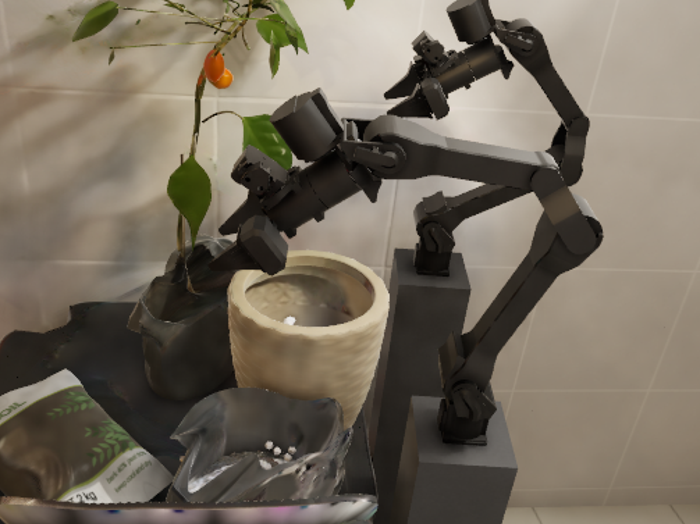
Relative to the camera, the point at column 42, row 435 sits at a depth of 116.2 cm.
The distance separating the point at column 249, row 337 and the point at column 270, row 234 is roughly 33.9 cm.
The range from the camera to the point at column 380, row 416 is 161.0 cm.
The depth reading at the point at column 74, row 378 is 130.5 cm.
